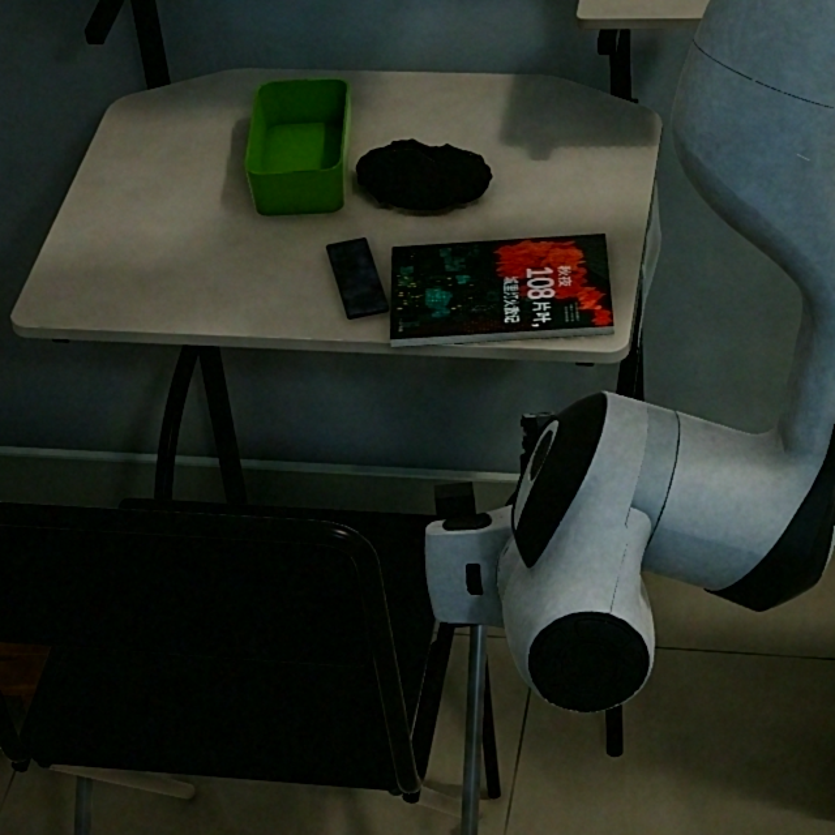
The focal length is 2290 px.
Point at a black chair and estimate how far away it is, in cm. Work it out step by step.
Position in the image: (242, 690)
Opposite edges: (43, 666), (487, 666)
Size in the image = 487 - 43 = 444 px
Actual size ≈ 45.1 cm
Depth = focal length · actual size / size in the image = 2290 · 45.1 / 444 = 232.6 cm
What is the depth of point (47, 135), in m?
2.706
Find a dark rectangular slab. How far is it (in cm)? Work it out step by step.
Position in the image: (355, 279)
Opposite edges: (336, 284), (376, 272)
Size in the image = √((376 - 336)² + (284 - 272)²) = 42 px
Actual size ≈ 4.2 cm
Depth = focal length · actual size / size in the image = 2290 · 4.2 / 42 = 229.0 cm
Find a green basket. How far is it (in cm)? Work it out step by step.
Position in the image: (287, 118)
Opposite edges: (247, 147), (349, 147)
Size in the image = 349 - 247 = 102 px
Actual size ≈ 10.5 cm
Depth = focal length · actual size / size in the image = 2290 · 10.5 / 102 = 235.7 cm
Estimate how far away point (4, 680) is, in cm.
271.9
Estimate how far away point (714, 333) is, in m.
2.738
